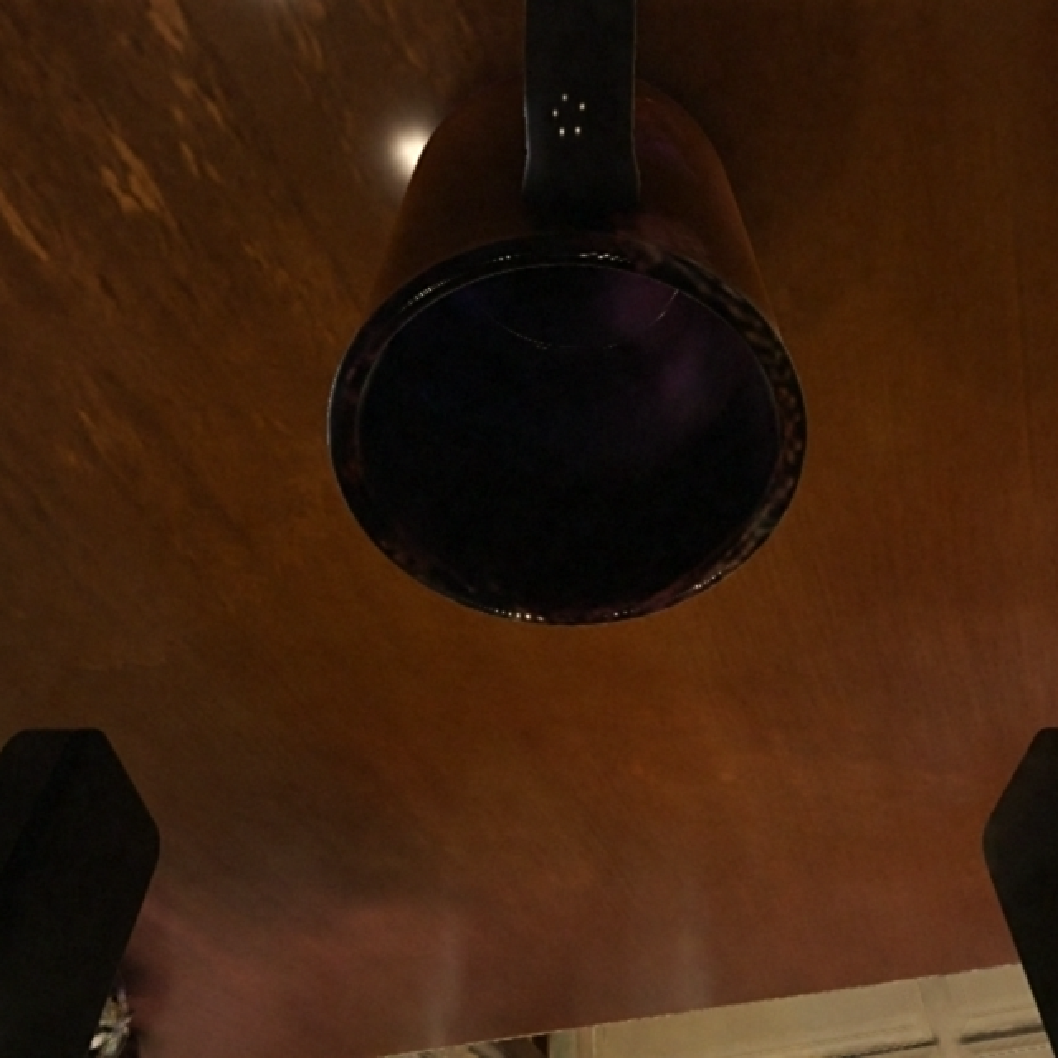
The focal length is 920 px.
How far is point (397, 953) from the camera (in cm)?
49.5
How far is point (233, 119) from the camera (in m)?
0.213
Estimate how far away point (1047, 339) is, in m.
0.250
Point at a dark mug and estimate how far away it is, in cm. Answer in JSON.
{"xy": [516, 341], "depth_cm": 24.7}
